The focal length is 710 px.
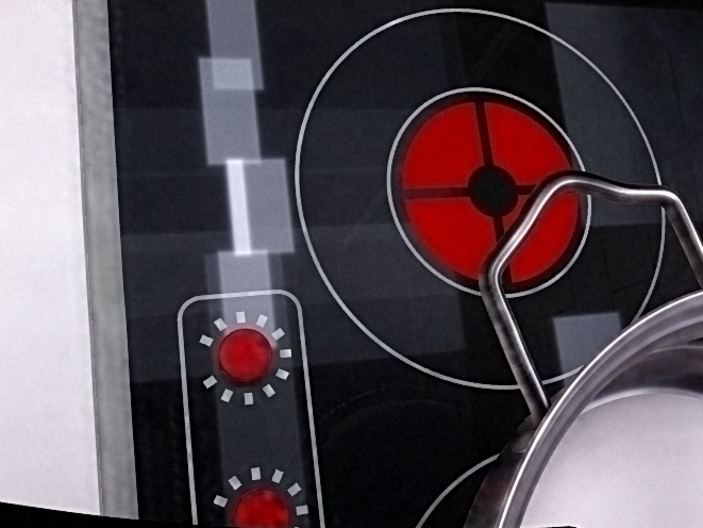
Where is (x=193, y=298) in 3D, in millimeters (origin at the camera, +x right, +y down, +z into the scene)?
(-36, 8, 165)

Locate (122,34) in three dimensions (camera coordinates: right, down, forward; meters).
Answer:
(-0.054, -0.054, 0.177)

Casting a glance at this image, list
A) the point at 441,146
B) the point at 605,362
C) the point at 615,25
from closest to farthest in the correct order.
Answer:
the point at 605,362, the point at 441,146, the point at 615,25

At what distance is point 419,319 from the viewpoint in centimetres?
17.5

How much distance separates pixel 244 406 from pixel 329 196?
5.5 cm

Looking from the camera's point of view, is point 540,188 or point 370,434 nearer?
point 540,188

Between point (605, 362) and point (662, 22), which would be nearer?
point (605, 362)

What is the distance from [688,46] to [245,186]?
0.142 m

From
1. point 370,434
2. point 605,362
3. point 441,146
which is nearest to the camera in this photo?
point 605,362

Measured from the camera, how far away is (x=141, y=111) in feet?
0.569

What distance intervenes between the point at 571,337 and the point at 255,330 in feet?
0.268

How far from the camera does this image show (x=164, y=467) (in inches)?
6.10

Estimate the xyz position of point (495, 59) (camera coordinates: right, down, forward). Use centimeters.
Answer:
(4.0, -5.6, 19.9)

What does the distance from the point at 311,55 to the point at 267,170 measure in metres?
0.034

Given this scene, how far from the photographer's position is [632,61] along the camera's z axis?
0.685 feet

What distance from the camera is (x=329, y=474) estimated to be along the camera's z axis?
162mm

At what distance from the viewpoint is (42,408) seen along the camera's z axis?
6.17 inches

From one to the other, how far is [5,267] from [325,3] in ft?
0.334

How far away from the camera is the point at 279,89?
182mm

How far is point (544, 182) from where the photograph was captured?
92mm

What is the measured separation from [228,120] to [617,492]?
0.122 m

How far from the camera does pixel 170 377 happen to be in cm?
16.0

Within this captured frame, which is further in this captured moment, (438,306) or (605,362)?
(438,306)
